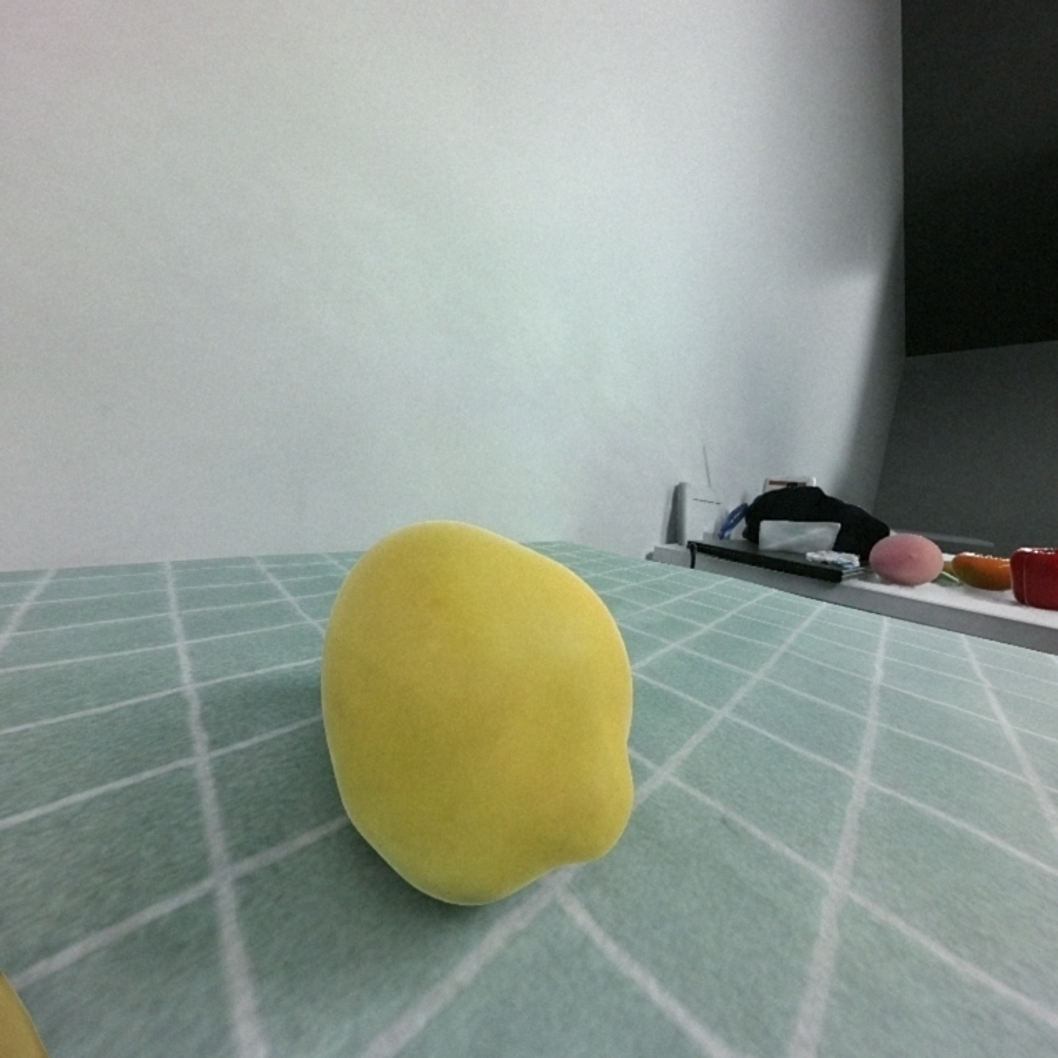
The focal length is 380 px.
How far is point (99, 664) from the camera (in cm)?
13.2
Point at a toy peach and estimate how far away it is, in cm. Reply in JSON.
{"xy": [918, 568], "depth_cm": 53.8}
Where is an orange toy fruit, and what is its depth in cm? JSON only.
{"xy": [999, 573], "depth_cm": 58.4}
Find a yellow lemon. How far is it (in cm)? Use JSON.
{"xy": [482, 772], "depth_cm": 5.4}
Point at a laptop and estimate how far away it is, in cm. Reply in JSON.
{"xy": [777, 559], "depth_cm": 58.8}
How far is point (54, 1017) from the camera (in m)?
0.05
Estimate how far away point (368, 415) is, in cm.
34.1
